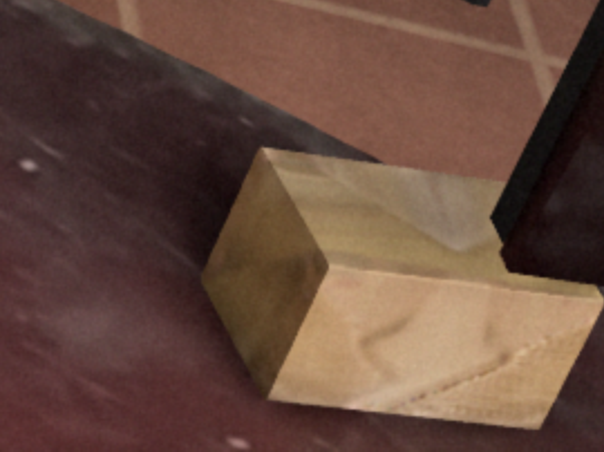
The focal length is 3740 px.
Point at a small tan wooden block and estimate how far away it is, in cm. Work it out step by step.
Pixel: (356, 249)
Opposite edges: (205, 265), (594, 320)
Size in pixels = sqrt((594 - 205)^2 + (320 - 265)^2) = 393 px
Real size: about 6.4 cm
Distance from the camera = focal length * real size / size in pixels = 3740 * 6.4 / 393 = 60.9 cm
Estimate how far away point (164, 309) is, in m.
0.606
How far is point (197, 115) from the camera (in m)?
0.659
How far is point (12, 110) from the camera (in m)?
0.637
